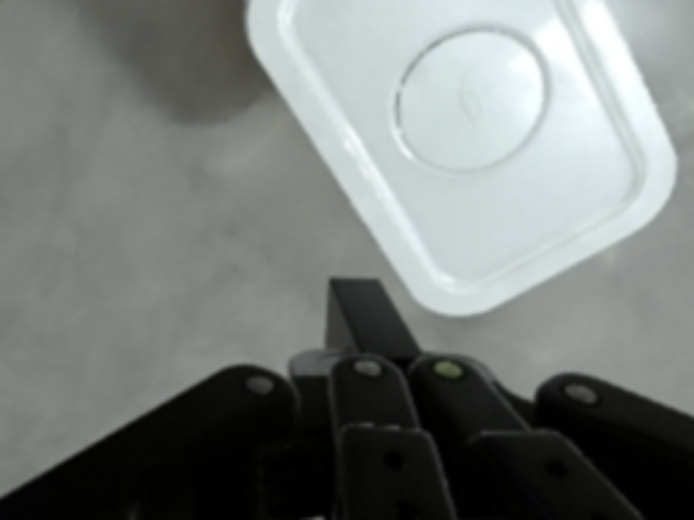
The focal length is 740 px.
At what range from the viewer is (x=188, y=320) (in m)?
0.47

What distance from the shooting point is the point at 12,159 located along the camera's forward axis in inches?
15.44

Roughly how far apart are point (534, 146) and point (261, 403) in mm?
194

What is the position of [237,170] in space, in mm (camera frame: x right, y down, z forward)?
(-66, -53, 429)

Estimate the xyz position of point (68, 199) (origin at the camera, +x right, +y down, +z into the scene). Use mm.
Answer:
(-165, -35, 413)

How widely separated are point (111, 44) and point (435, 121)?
202 mm

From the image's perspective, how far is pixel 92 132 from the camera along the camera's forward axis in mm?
396

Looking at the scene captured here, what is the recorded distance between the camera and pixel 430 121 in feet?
0.87

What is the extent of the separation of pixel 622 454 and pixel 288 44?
163 millimetres

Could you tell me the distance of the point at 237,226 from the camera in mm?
448

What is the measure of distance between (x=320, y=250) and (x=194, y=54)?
14.8 centimetres

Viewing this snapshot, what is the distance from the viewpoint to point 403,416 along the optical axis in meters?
0.12

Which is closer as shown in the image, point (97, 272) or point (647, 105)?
point (647, 105)

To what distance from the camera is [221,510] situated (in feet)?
0.41

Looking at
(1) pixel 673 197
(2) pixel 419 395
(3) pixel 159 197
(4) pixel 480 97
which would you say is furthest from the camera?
(1) pixel 673 197

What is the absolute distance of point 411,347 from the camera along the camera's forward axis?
0.462 feet
